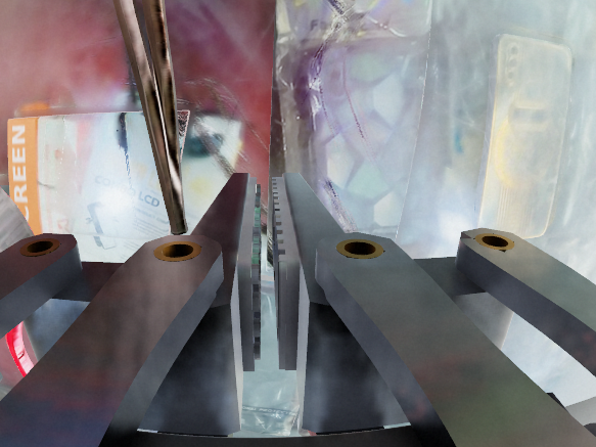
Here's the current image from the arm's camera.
Which of the spot at pixel (282, 359) or the curved metal tweezers at pixel (162, 138) is the shorter distance from the camera? Reply in plain English.
=> The spot at pixel (282, 359), it seems.
Which of the spot at pixel (152, 47) or the spot at pixel (101, 408) is the shorter distance from the camera? Reply in plain English.
=> The spot at pixel (101, 408), it seems.
Which of the spot at pixel (165, 133) or the spot at pixel (100, 345) is the shorter distance from the camera? Reply in plain English.
=> The spot at pixel (100, 345), it seems.
